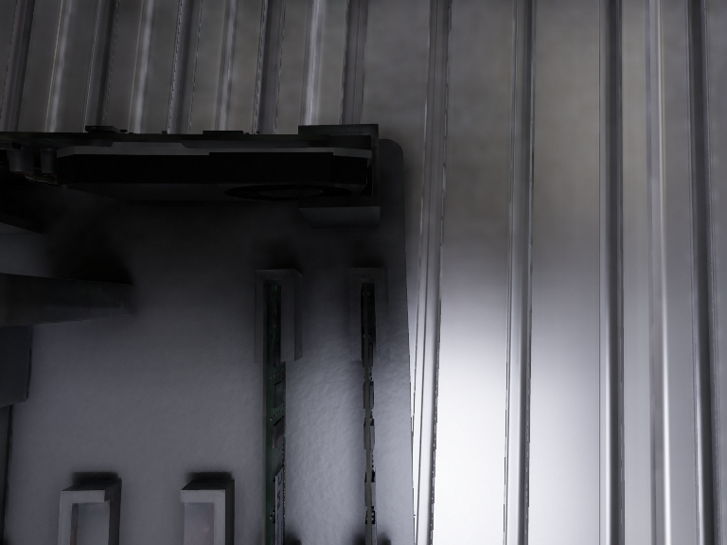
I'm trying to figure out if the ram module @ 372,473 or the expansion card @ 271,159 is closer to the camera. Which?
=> expansion card
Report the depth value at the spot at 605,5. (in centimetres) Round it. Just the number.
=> 22
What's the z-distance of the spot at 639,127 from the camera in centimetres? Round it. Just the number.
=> 21
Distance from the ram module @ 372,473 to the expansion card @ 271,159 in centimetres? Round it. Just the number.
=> 12
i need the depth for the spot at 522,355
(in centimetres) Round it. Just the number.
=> 21
